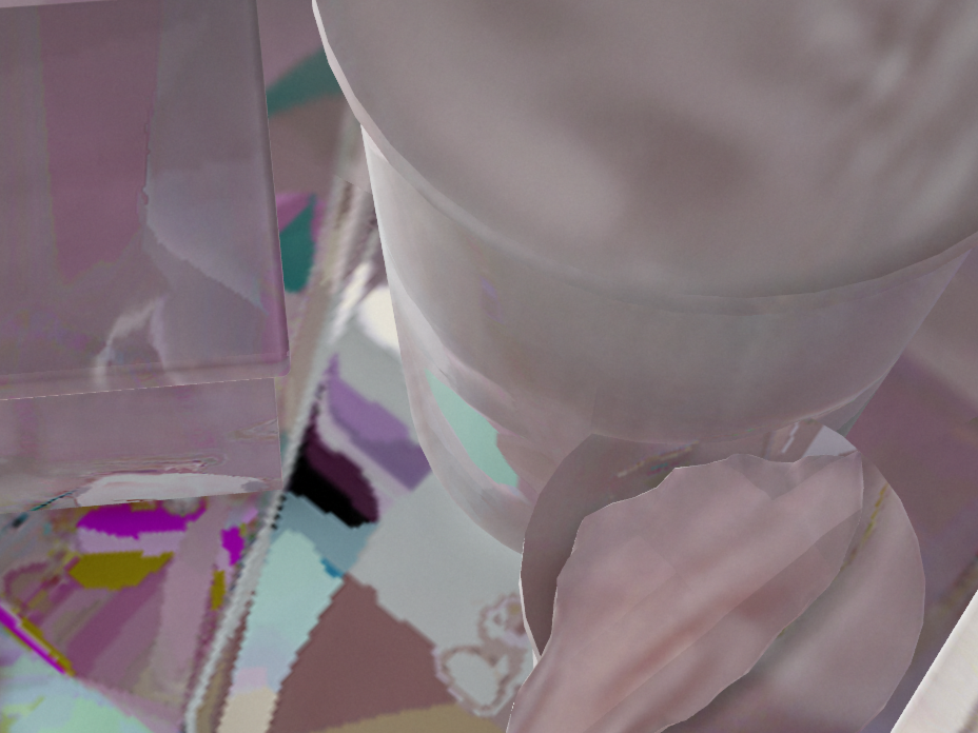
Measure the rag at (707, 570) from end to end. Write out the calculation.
True span ≈ 23.1 cm
Edge pixels: (515, 699), (861, 467)
Apparent span = √((861 − 515)² + (699 − 467)²) = 417 px
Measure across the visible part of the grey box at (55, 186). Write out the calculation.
True span ≈ 31.8 cm
Edge pixels: (42, 4), (79, 506)
Apparent span = √((79 − 42)² + (506 − 4)²) = 503 px
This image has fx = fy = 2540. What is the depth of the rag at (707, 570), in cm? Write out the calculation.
Distance from the camera = focal length × true span / apparent span = 2540 × 23.1 / 417 = 140.7 cm
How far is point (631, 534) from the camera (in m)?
1.35
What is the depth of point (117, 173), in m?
1.48
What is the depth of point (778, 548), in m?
1.35
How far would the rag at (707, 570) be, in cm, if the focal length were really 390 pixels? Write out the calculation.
Distance from the camera = focal length × true span / apparent span = 390 × 23.1 / 417 = 21.6 cm
